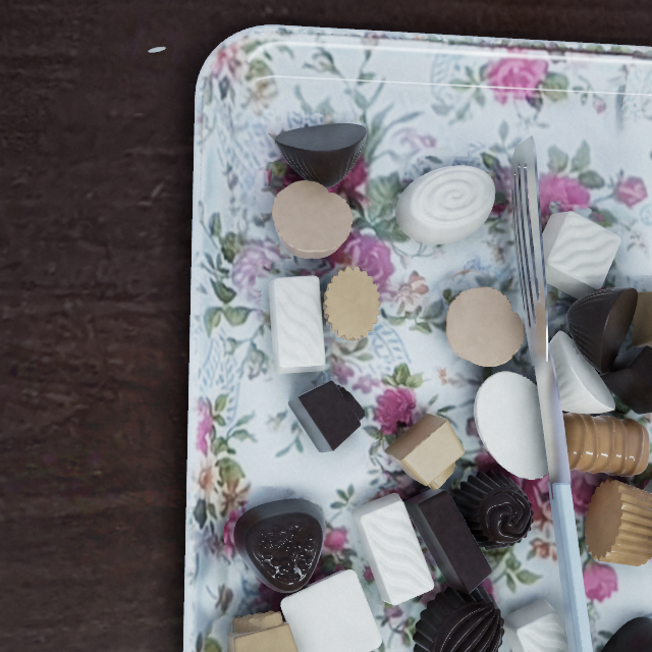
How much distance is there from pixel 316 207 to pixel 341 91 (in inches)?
2.18

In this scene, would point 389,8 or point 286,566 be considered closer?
point 286,566

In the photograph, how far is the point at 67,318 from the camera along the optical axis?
26.6 centimetres

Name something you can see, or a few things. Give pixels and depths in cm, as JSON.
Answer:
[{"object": "light brown sweet", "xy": [496, 330], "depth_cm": 26.2}, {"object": "small dark sweet", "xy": [449, 523], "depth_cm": 25.0}, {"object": "light brown chocolate", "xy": [302, 205], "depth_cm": 26.2}, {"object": "dark chocolate", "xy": [292, 525], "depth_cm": 24.4}]

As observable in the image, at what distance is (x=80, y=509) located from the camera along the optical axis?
0.258 metres

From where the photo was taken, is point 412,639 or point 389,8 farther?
point 389,8

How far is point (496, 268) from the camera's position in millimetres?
283

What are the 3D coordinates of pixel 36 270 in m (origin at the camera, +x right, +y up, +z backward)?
(-0.107, 0.020, -0.267)

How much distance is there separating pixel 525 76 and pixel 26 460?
0.240m

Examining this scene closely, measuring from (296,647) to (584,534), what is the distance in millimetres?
116

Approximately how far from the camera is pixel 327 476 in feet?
0.870

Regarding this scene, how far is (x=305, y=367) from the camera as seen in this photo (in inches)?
10.19

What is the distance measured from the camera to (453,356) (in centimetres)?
27.6

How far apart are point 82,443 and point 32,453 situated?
0.057 feet

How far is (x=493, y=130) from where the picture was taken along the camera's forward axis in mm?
290

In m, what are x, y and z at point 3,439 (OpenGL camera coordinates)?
(-0.115, -0.040, -0.258)

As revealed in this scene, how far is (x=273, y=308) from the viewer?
0.262 m
